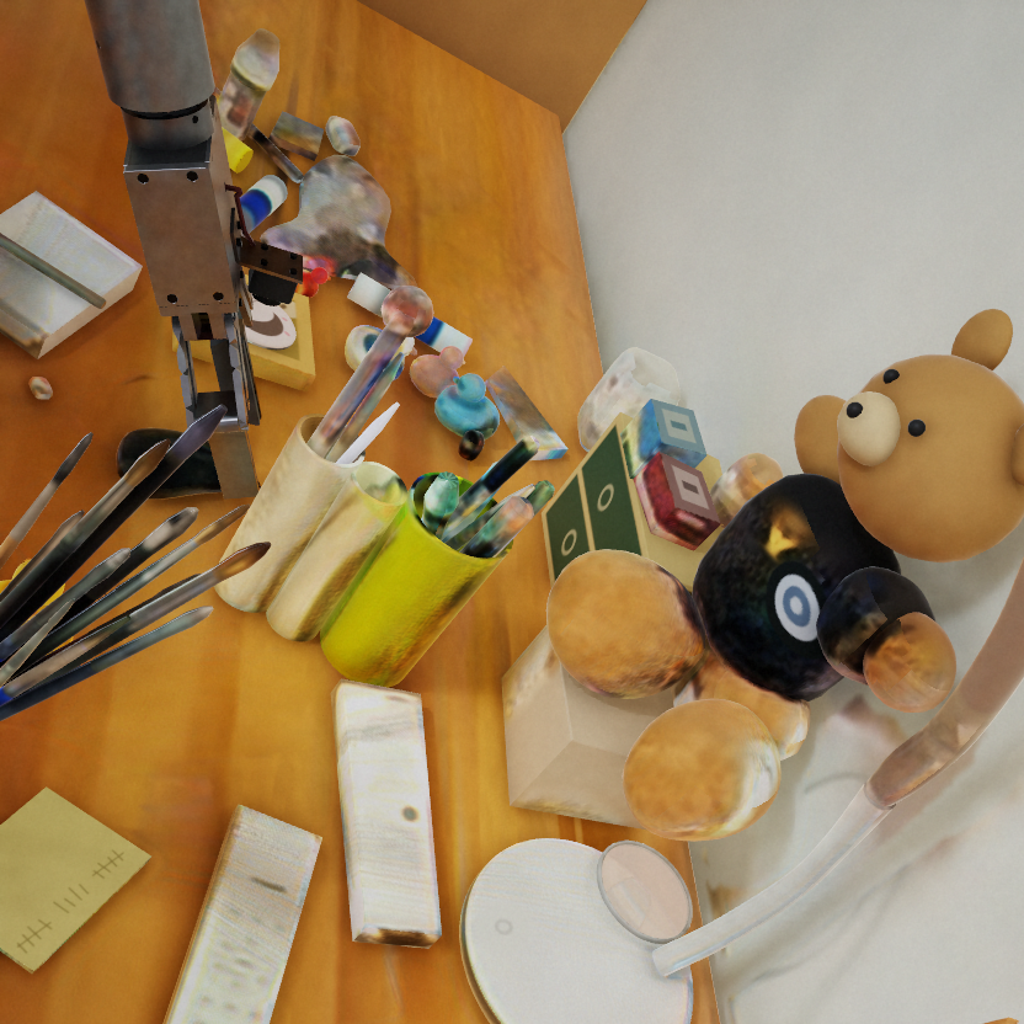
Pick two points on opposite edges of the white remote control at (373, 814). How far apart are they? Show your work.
True size ≈ 4.9 cm
Edge pixels: (342, 817), (430, 810)
Size in pixels = √((430 - 342)² + (817 - 810)²) = 88 px
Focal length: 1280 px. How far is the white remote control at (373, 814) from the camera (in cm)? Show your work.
Depth = focal length × true size / size in pixels = 1280 × 4.9 / 88 = 71.3 cm
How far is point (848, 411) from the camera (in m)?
0.64
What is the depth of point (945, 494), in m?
0.63
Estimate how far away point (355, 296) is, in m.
1.00
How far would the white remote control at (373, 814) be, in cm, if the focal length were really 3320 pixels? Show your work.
Depth = focal length × true size / size in pixels = 3320 × 4.9 / 88 = 184.9 cm
